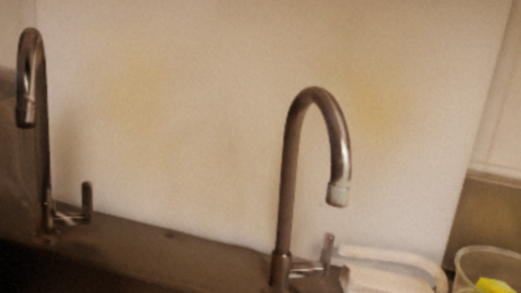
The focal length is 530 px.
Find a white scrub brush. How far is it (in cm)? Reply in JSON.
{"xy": [388, 290], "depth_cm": 63.5}
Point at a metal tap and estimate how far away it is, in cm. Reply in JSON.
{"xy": [281, 264], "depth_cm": 62.5}
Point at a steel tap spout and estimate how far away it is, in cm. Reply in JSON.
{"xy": [28, 68], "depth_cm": 48.3}
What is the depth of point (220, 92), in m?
0.67
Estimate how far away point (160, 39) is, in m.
0.66
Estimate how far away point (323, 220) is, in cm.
69.2
